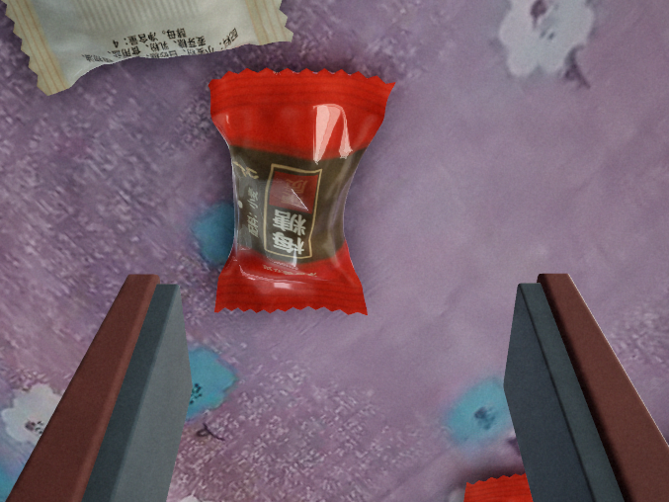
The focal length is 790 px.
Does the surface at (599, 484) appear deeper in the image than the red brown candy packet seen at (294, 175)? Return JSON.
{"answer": false}
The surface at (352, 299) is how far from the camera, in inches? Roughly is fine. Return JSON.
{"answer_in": 8}
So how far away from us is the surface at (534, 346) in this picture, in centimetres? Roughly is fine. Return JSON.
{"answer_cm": 10}
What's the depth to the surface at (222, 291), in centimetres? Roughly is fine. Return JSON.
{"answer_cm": 19}
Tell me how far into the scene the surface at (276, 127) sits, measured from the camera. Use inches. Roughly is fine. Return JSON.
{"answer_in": 7}
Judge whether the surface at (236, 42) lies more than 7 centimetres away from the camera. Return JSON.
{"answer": true}
